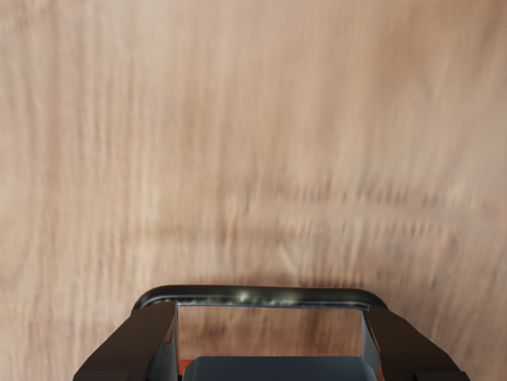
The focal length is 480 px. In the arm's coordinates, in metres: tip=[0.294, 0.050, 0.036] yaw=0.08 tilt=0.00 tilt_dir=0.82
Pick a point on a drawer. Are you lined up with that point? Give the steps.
Drawer: pixel (287, 298)
Where the gripper would land: (262, 221)
Gap right in the picture ≈ 0.009 m
Gap up in the picture ≈ -0.016 m
Picture right, in the arm's axes = (cos(yaw), sin(yaw)) = (cos(0.08), sin(0.08)) = (0.997, 0.080)
Picture up, in the arm's axes = (-sin(yaw), cos(yaw)) = (-0.080, 0.997)
Move = gap right · picture right + gap up · picture up = 0.009 · (0.997, 0.080) + (-0.016) · (-0.080, 0.997) = (0.010, -0.015) m
New position = tip + move = (0.294, 0.050) + (0.010, -0.015) = (0.304, 0.035) m
Distance to move = √(0.010² + (-0.015)²) = 0.018 m
Lined up (within 0.02 m)? 0.018 < 0.02, so yes
